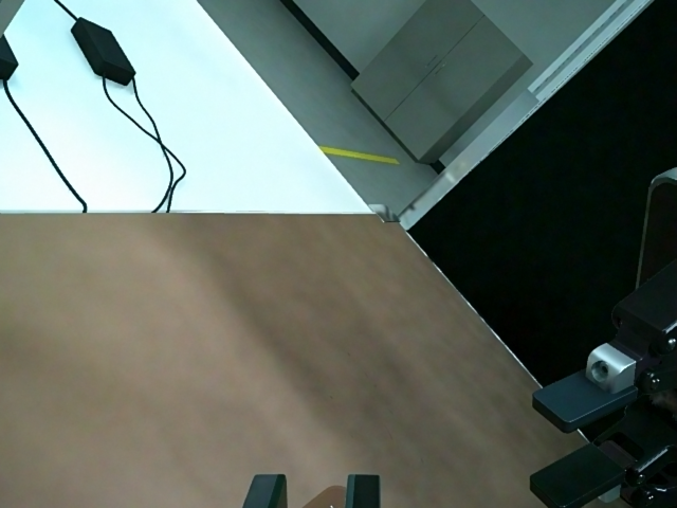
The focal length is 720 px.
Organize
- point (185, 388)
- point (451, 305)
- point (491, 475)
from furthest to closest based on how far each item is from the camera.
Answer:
point (451, 305), point (491, 475), point (185, 388)

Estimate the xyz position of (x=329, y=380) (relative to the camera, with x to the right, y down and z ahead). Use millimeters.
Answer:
(-11, 160, 919)

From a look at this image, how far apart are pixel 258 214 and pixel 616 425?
833mm

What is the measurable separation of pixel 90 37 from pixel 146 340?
58.0cm

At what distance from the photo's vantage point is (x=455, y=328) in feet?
4.62

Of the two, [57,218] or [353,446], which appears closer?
[57,218]

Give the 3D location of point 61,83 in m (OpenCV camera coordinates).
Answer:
(-0.375, -0.232, 0.981)

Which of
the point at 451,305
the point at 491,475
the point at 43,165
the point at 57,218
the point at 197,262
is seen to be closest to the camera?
the point at 57,218

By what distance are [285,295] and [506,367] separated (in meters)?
0.64

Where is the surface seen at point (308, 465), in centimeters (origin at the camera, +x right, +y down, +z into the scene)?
(-3.2, 22.2, 76.1)

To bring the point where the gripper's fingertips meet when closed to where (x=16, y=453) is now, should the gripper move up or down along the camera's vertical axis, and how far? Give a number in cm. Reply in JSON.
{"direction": "down", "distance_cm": 8.7}

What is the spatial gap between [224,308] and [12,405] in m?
0.34

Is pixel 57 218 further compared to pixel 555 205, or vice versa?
pixel 555 205

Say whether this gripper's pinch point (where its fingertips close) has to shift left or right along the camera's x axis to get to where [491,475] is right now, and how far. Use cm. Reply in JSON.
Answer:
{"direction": "right", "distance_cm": 22.7}

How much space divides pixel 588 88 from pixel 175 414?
1.15 meters

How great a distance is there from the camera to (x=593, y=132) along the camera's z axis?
1.49 m

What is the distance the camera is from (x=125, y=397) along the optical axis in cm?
64.1

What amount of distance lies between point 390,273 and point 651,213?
0.96 m

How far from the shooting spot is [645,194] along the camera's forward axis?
145.4 centimetres

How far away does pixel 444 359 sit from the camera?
1253mm

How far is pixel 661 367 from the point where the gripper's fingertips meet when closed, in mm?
206

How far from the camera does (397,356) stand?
3.675 feet

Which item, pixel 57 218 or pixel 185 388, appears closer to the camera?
pixel 185 388

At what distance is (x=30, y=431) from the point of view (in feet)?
1.79

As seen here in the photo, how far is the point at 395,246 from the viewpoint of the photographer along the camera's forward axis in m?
1.51

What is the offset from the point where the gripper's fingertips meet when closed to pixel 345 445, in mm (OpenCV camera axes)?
(12, 164, 683)

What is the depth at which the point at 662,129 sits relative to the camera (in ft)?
4.71
